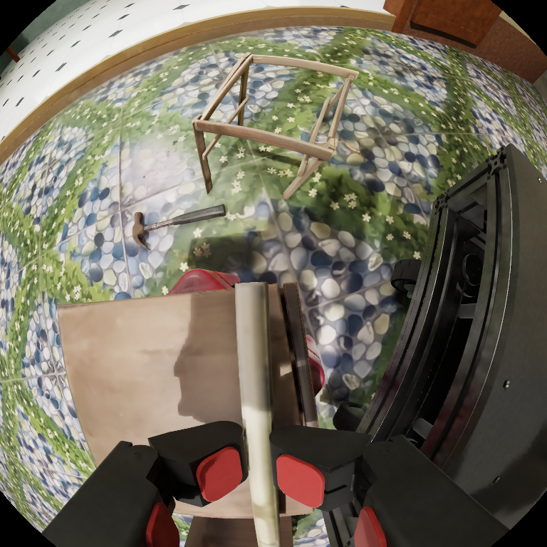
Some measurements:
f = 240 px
I want to know how far point (119, 358) is from the camera.
A) 384 mm
B) 254 mm
C) 167 mm
C
What depth would a depth sensor at the camera report for point (231, 305)?
A) 50 mm
B) 174 mm
C) 93 mm
D) 27 mm
B
Say which is more distant from the camera: point (46, 311) or point (96, 93).
A) point (46, 311)
B) point (96, 93)
B
how far away is point (196, 369) from the camera in this shot
A) 167 mm
B) 1047 mm
C) 308 mm
D) 568 mm
A
